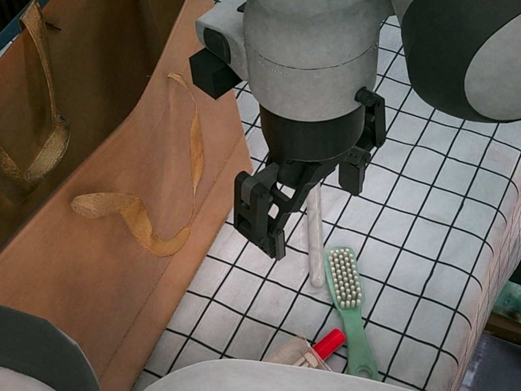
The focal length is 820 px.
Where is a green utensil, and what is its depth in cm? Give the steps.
Location: (345, 262)
Edge pixels: (336, 246), (361, 370)
Size in the image = sqrt((361 - 336)^2 + (370 - 246)^2) = 126 px
Physical size ≈ 13.3 cm
Depth = focal length * physical size / size in the image = 820 * 13.3 / 126 = 86.6 cm
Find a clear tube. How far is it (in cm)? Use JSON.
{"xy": [316, 226], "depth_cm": 87.2}
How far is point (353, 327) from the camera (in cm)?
80.8
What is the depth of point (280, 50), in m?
0.495
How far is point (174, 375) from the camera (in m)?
0.205
